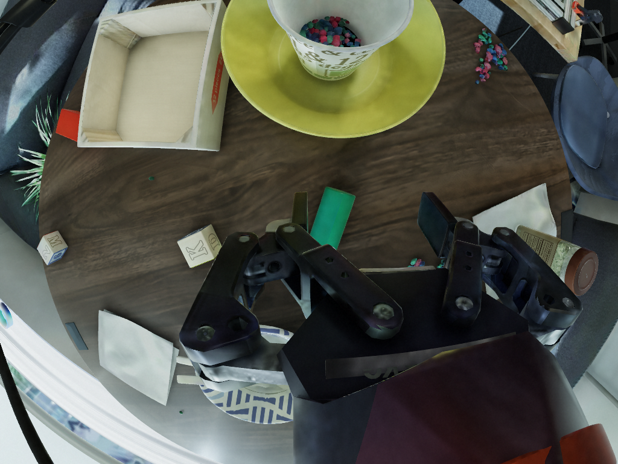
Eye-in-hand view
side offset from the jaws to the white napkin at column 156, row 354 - Left: 0.23 m
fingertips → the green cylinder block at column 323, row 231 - 0.09 m
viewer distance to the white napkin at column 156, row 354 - 0.31 m
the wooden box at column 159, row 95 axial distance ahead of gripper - 0.13 m
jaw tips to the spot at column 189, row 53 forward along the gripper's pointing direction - 0.14 m
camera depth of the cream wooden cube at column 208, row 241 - 0.26 m
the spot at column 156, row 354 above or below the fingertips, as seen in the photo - Below
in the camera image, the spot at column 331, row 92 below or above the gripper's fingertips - Above
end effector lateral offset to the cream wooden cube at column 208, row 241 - Left: 0.13 m
